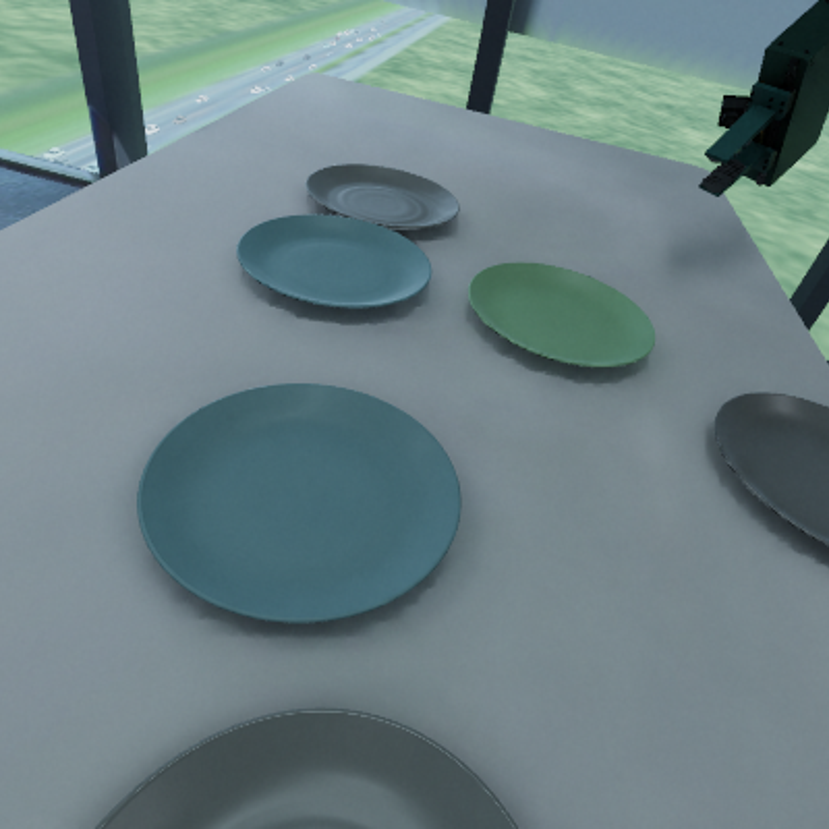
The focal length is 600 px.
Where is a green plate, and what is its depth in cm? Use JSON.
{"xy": [535, 299], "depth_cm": 60.6}
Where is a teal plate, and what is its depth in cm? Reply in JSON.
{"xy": [276, 541], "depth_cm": 33.2}
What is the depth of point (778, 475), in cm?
45.8
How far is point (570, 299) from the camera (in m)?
0.620
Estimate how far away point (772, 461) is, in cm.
47.0
